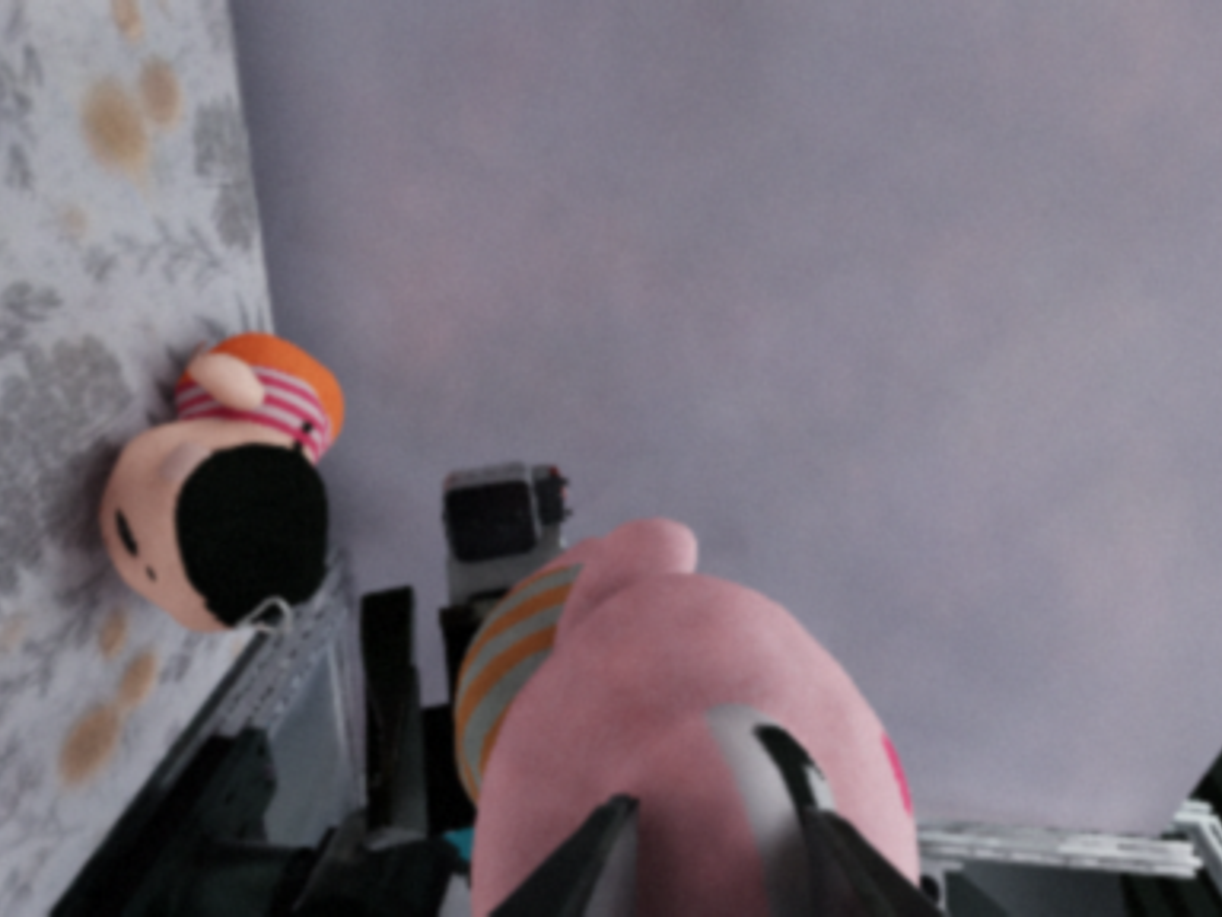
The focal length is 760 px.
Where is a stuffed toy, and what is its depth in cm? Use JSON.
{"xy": [195, 507], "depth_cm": 34.6}
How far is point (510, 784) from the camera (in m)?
0.136
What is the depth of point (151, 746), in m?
0.444
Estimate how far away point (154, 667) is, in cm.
43.8
